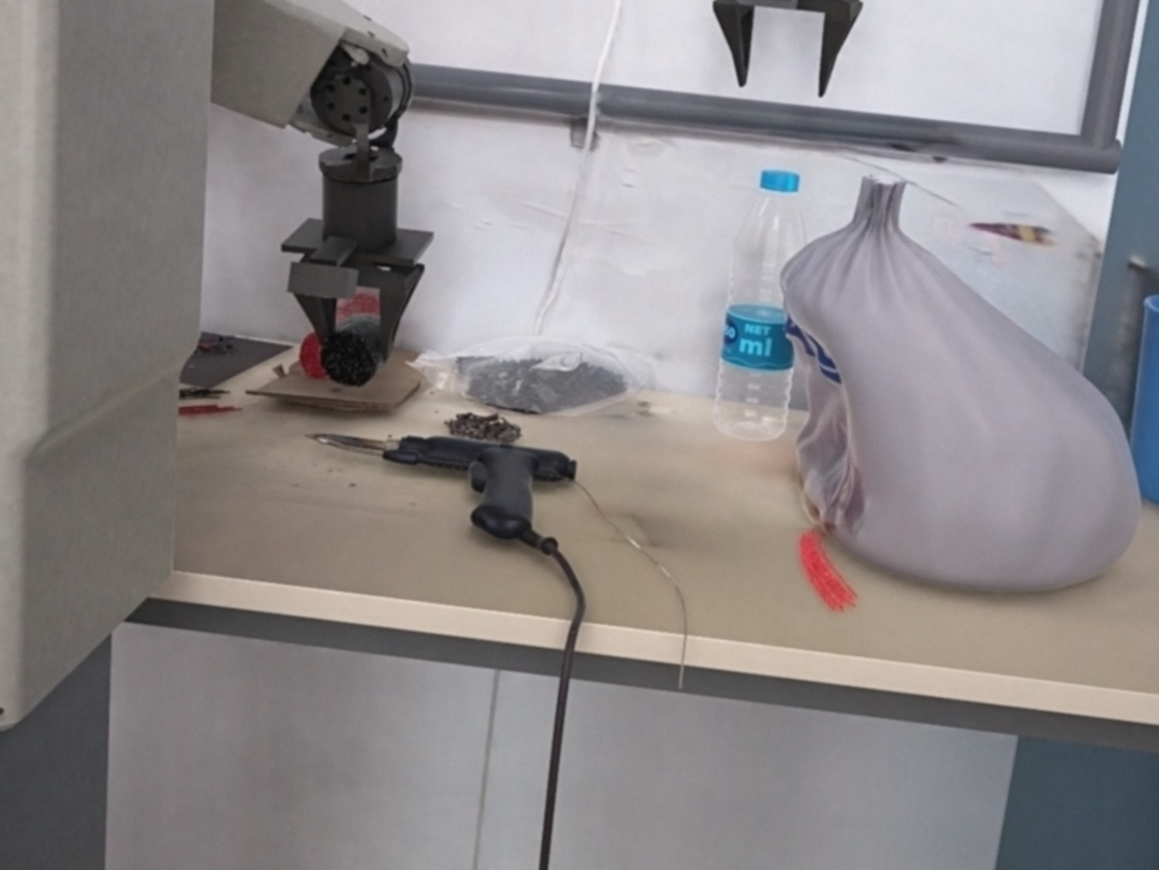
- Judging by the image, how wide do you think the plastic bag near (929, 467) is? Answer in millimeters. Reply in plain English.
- The plastic bag near (929, 467): about 194 millimeters.
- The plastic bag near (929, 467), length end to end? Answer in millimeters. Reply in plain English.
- Approximately 287 millimeters.
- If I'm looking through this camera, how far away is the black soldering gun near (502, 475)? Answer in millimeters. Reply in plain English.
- It's roughly 871 millimeters from the lens.
